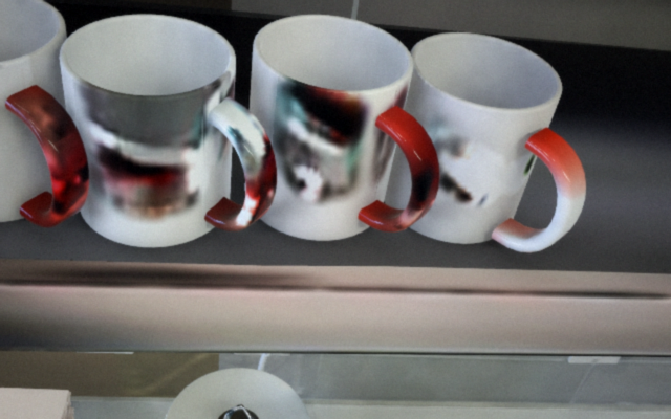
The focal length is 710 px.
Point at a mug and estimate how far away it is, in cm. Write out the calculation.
Pixel: (161, 181)
Endpoints: (154, 14), (185, 241)
Span in pixels = sqrt((185 - 154)**2 + (241 - 14)**2) = 229 px
Physical span ~ 11.9 cm
Distance from the camera = focal length * physical span / span in pixels = 710 * 11.9 / 229 = 36.9 cm
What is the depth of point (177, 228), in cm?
36.5
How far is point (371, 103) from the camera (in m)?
0.336
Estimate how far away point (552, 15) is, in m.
0.622
